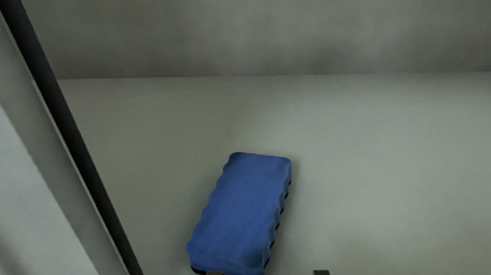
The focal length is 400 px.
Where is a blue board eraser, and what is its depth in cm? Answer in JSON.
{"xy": [265, 180], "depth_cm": 30.6}
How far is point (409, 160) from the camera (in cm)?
34.5
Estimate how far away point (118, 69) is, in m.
0.482
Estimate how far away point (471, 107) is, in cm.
39.8
